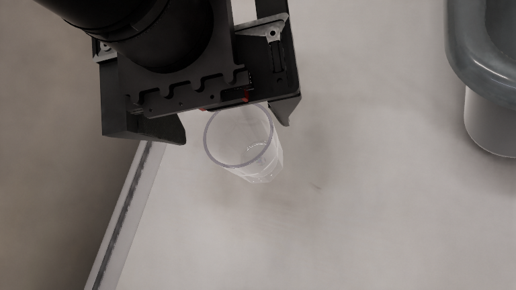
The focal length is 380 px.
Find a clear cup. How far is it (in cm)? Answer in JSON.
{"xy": [241, 133], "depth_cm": 37.6}
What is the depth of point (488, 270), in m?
0.297
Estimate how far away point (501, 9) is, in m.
0.373
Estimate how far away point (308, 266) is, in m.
0.338
